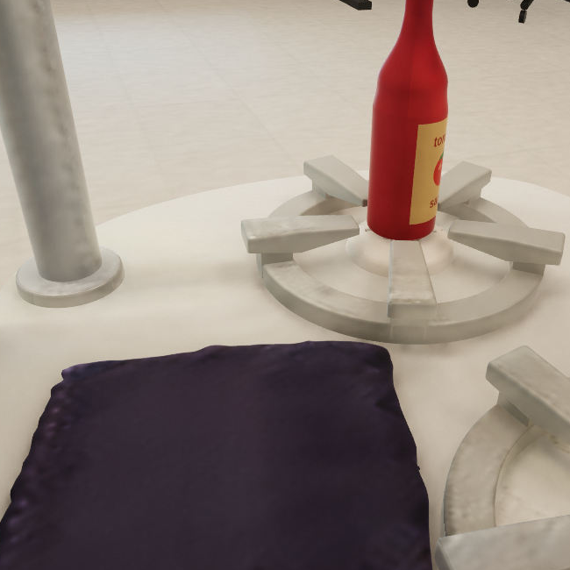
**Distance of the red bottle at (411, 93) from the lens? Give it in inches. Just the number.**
9.9

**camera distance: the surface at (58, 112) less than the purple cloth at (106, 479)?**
No

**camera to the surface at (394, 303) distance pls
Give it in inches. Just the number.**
9.2

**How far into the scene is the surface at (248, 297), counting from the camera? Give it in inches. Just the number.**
11.0

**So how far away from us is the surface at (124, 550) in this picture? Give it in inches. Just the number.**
6.8

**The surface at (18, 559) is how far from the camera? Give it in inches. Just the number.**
6.8

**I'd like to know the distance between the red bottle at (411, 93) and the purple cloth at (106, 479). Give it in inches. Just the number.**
6.8

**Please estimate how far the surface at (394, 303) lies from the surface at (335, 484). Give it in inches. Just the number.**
2.9

